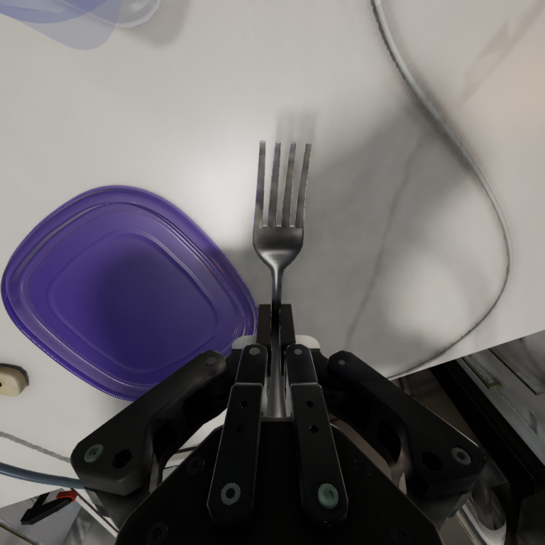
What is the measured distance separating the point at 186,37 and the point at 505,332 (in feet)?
1.02

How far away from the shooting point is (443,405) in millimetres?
833

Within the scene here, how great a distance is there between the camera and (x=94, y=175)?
0.18 m

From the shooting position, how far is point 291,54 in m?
0.15

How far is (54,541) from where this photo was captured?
0.91 meters

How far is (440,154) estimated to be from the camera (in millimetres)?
174

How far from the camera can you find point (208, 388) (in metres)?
0.12

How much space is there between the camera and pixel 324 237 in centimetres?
19.7

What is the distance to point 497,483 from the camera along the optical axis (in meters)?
0.55

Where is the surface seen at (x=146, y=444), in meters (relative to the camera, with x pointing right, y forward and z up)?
(-0.040, 0.089, -0.055)

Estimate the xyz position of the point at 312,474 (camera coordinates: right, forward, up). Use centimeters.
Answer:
(1.1, 7.7, -5.5)

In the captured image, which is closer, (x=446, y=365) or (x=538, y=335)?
(x=538, y=335)

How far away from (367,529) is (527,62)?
23.1cm

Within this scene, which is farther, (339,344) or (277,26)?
(339,344)

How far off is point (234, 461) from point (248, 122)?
167 millimetres

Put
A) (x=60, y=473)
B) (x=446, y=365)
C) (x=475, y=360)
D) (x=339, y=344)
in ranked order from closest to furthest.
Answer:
(x=339, y=344), (x=60, y=473), (x=475, y=360), (x=446, y=365)

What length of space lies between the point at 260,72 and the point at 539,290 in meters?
0.26

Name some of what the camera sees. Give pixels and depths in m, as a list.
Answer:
- silver fork [279, 252]: 0.150 m
- charging cable [446, 129]: 0.161 m
- cord [50, 481]: 0.280 m
